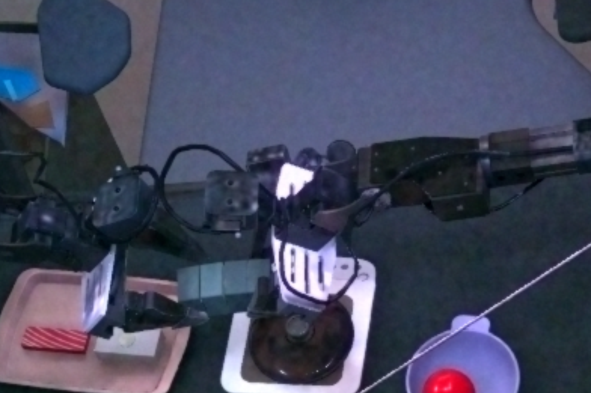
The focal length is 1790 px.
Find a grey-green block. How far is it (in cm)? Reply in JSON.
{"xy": [216, 277], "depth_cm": 169.3}
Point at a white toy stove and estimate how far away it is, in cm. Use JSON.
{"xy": [342, 383], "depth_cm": 191.1}
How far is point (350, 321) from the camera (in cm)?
194.4
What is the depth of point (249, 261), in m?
1.700
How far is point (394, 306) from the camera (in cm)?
199.3
